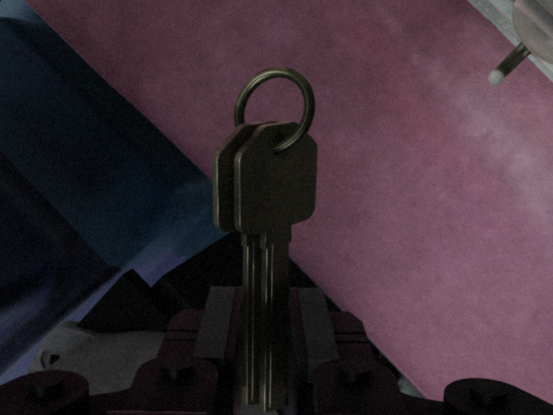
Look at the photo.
Looking through the camera, the keys located at (266, 170) is about 0.145m away.
A string stretched from the spot at pixel (252, 223) to the keys located at (266, 170) would measure 0.010m.
Comparing how far the spot at pixel (358, 340) and the spot at pixel (69, 399) are from the camera, the nearer is the spot at pixel (69, 399).
